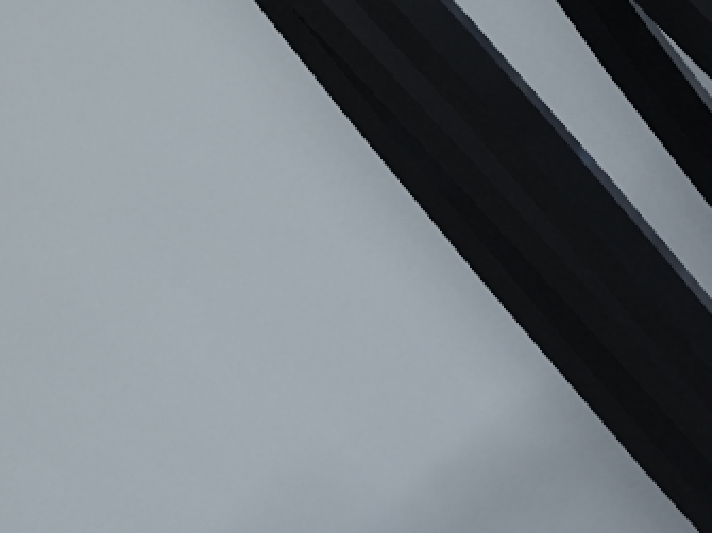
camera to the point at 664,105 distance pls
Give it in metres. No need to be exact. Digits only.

0.60

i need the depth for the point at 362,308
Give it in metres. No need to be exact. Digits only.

0.62

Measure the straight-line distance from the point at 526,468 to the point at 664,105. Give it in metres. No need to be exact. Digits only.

0.03

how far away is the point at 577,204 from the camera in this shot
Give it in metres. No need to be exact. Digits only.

0.57

